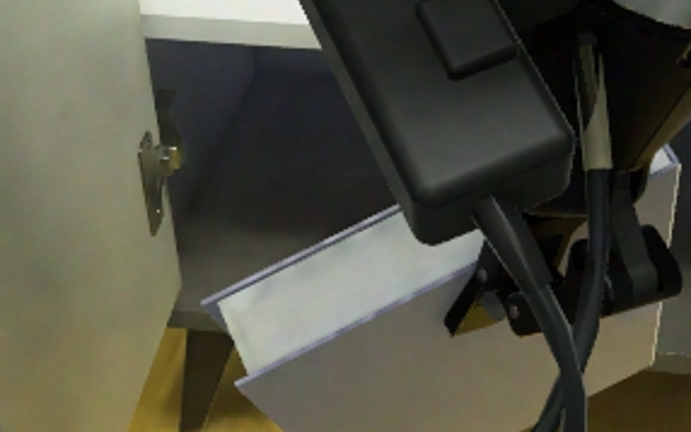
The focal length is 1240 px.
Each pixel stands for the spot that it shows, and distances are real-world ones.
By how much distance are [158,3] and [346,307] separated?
0.339m

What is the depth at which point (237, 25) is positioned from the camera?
68.5 cm

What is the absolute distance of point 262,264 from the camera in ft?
2.721

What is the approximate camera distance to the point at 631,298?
1.125 feet

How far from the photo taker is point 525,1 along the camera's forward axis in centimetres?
28.3

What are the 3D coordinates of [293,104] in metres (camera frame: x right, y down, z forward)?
(-0.041, -0.089, 0.992)

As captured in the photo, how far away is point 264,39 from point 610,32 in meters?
0.408

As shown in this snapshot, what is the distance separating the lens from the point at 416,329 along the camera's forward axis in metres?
0.436

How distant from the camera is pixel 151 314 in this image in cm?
74.2

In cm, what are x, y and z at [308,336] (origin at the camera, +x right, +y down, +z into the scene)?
(-1.2, 4.0, 41.5)

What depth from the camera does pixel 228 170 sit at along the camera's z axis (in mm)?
921

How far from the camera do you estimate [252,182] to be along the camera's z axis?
907 millimetres

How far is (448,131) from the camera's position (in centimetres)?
24.9

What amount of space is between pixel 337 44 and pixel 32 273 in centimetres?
32.7

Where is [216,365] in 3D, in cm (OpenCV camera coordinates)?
(-8.8, 10.2, 85.1)
